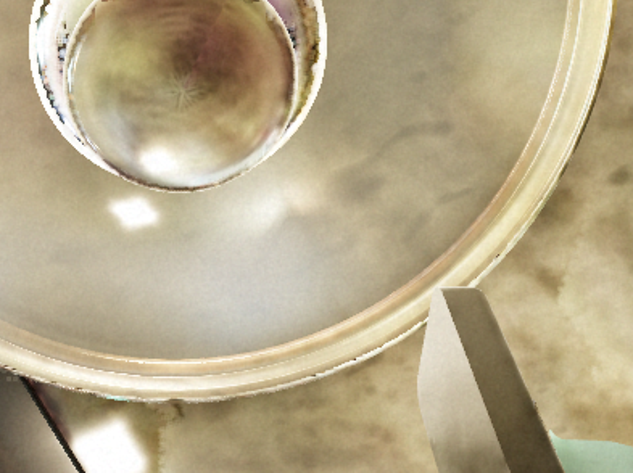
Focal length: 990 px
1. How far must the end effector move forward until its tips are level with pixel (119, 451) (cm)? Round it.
8 cm
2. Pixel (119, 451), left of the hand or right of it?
left
